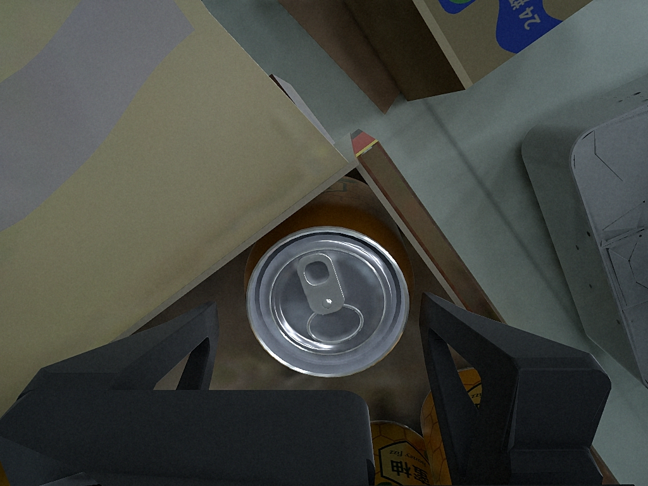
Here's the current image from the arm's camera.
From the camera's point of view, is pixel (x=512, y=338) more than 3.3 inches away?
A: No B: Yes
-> B: Yes
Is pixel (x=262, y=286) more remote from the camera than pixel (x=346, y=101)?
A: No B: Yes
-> A: No
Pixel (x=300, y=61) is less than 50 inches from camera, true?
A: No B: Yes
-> B: Yes
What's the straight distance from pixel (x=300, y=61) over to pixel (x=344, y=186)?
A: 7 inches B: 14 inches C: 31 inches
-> C: 31 inches
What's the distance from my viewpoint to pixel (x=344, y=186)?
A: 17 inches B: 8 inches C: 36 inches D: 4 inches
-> B: 8 inches
